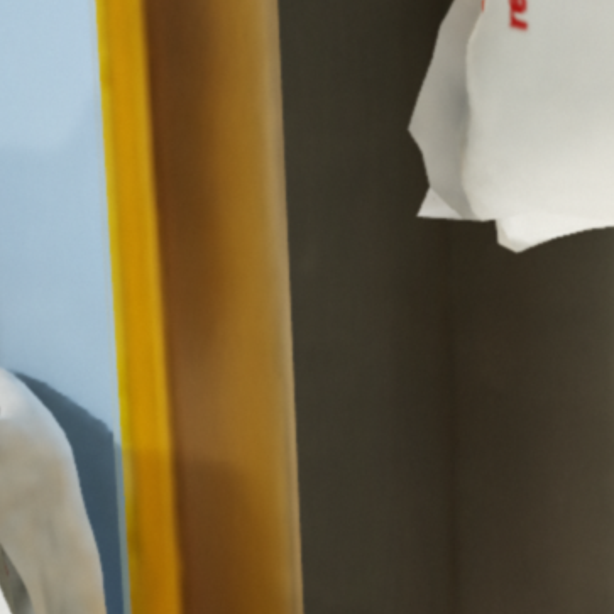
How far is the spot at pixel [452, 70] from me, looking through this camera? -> 20.4 centimetres.
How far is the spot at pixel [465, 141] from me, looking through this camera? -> 19.4 centimetres.
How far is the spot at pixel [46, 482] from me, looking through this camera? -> 22.3 centimetres.
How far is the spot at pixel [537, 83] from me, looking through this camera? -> 16.5 centimetres.
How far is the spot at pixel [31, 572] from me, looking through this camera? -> 21.0 centimetres.
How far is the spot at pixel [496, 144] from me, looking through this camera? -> 18.1 centimetres.
